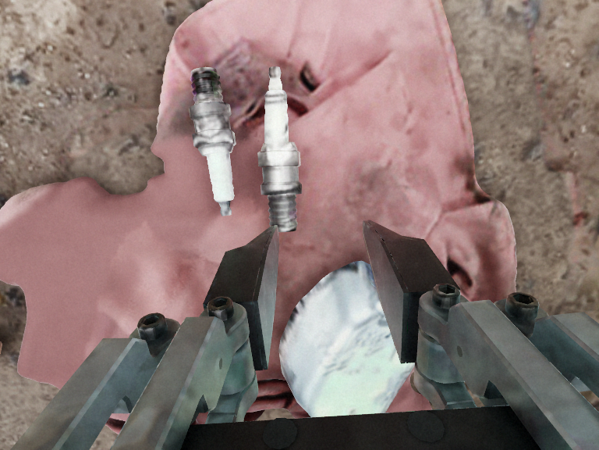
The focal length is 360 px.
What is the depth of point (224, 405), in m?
0.074
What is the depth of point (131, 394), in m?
0.057
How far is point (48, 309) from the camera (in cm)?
19.4
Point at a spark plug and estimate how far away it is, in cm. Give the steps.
Pixel: (212, 144)
Endpoints: (202, 67), (226, 215)
Size in pixels = √((226 − 202)² + (215 − 67)²) = 150 px
True size ≈ 7.1 cm
Depth = focal length × true size / size in pixels = 360 × 7.1 / 150 = 17.0 cm
